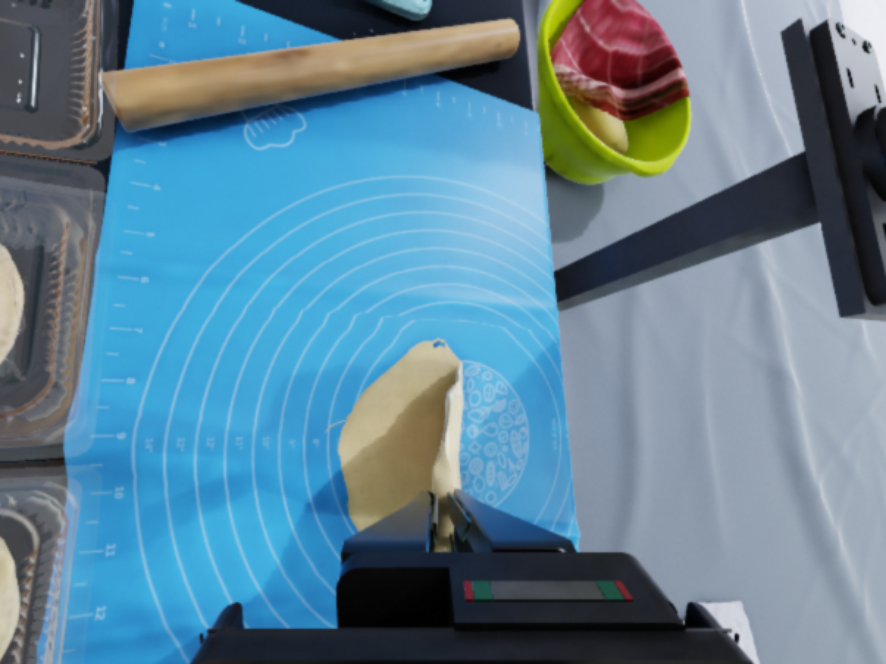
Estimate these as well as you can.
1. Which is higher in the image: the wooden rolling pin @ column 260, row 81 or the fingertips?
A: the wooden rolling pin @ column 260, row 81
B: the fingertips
A
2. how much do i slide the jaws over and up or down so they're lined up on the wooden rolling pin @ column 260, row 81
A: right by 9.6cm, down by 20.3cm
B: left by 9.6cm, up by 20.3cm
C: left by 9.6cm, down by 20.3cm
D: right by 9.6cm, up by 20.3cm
B
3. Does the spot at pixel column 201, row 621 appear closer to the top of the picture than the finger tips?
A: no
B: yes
A
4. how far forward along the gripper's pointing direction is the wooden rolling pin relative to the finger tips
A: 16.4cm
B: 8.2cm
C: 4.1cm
B
